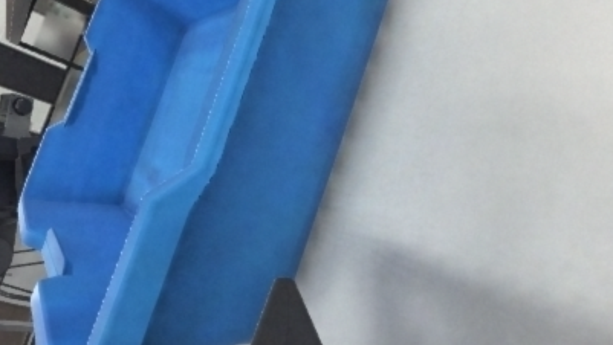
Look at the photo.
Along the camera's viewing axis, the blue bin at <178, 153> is 11.8 inches out.
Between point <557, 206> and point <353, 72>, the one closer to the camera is point <557, 206>.
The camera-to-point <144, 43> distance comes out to 14.3 inches.
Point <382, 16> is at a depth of 6.8 inches.
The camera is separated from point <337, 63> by 5.9 inches.
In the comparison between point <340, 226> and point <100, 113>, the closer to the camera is point <340, 226>.
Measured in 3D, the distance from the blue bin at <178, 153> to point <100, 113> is 4.4 inches.
